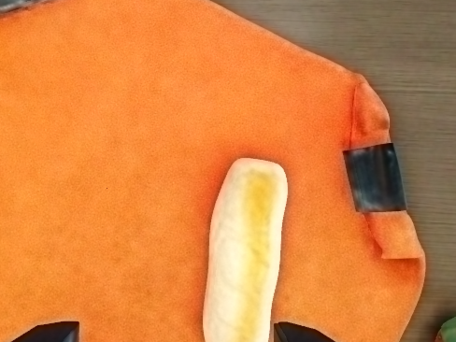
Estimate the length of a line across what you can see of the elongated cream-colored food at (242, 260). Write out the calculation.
Actual size ≈ 3.2 cm
Endpoints: (209, 257), (279, 264)
Apparent size = √((279 − 209)² + (264 − 257)²) = 70 px
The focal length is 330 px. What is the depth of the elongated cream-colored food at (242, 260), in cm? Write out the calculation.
Depth = focal length × actual size / apparent size = 330 × 3.2 / 70 = 15.1 cm
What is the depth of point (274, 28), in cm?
18.2
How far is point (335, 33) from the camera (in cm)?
18.0
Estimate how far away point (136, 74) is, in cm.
17.9
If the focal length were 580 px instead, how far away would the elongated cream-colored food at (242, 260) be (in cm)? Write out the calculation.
Depth = focal length × actual size / apparent size = 580 × 3.2 / 70 = 26.5 cm
